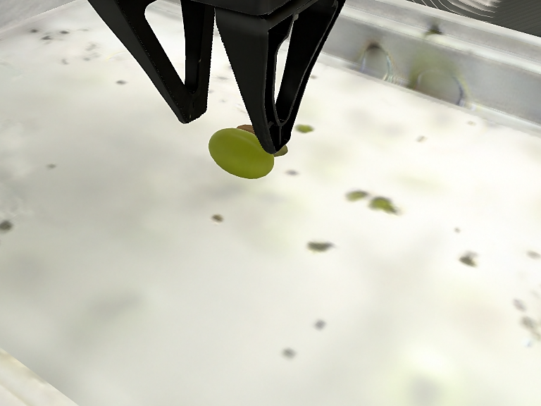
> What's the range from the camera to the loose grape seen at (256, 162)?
26.9 cm.
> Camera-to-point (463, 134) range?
31.4 cm.
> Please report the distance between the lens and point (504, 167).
29.4 cm.
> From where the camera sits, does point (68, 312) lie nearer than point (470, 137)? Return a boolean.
True
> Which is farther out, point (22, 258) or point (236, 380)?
Point (22, 258).
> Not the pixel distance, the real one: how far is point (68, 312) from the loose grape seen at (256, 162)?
9.8 cm.
